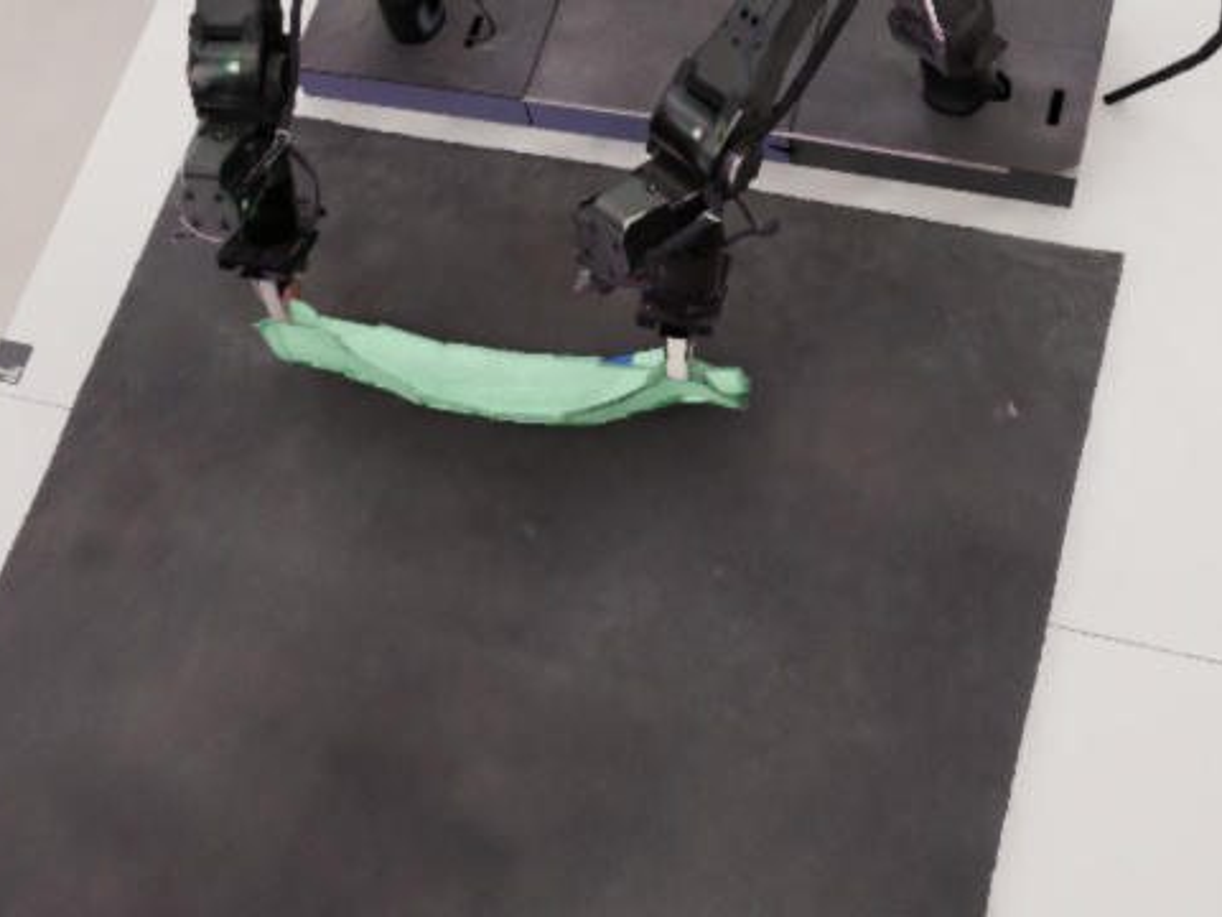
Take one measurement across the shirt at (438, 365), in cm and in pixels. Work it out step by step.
Actual size ≈ 46.0 cm
Opposite edges: (267, 342), (748, 407)
Apparent size = √((748 − 267)² + (407 − 342)²) = 485 px
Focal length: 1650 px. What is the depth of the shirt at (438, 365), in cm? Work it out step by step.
Distance from the camera = focal length × actual size ÷ apparent size = 1650 × 46.0 ÷ 485 = 156.5 cm
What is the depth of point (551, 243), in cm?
166.0
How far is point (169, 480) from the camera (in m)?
1.648
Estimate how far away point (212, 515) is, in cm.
162.2
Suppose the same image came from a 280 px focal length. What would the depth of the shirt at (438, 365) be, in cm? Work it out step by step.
Distance from the camera = focal length × actual size ÷ apparent size = 280 × 46.0 ÷ 485 = 26.6 cm
